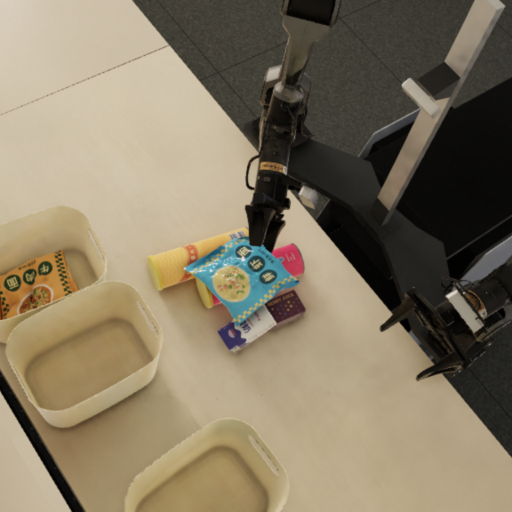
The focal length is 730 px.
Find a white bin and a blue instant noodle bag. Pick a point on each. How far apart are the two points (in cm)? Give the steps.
White bin: pixel (89, 348), depth ≈ 135.9 cm
Blue instant noodle bag: pixel (244, 265), depth ≈ 135.4 cm
Difference across the image ≈ 32.7 cm
Depth difference = 135.9 − 135.4 = 0.5 cm
Straight-line distance = √(difference across the image² + depth difference²) = √(32.7² + 0.5²) = 32.7 cm
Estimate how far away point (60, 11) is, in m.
1.749
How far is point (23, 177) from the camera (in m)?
1.515
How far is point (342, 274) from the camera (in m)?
1.522
